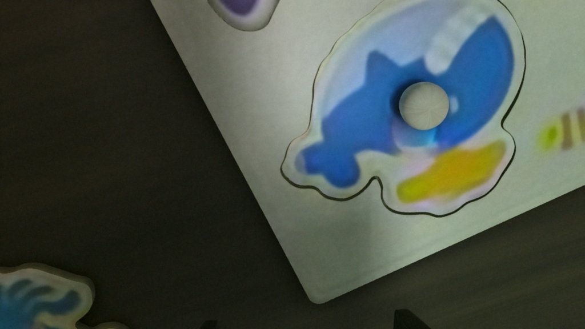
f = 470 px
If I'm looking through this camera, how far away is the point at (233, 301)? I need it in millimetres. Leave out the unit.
161
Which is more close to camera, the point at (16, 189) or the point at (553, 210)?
point at (16, 189)
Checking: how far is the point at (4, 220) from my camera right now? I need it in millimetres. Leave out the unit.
140
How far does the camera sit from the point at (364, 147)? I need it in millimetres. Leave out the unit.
138
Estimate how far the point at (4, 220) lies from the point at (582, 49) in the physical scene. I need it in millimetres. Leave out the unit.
178
